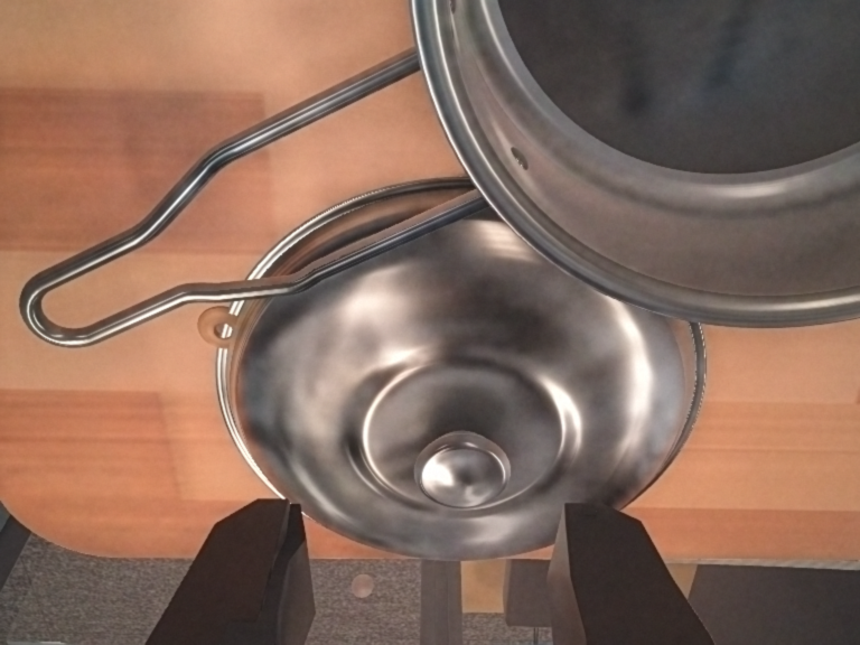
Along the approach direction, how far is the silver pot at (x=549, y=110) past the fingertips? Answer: ~3.7 cm.
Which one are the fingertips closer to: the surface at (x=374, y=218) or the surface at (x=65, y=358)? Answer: The surface at (x=374, y=218).
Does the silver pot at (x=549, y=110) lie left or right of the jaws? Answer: Right.
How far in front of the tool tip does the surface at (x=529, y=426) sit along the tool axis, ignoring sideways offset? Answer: ~2.5 cm.
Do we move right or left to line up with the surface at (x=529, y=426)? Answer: Right.
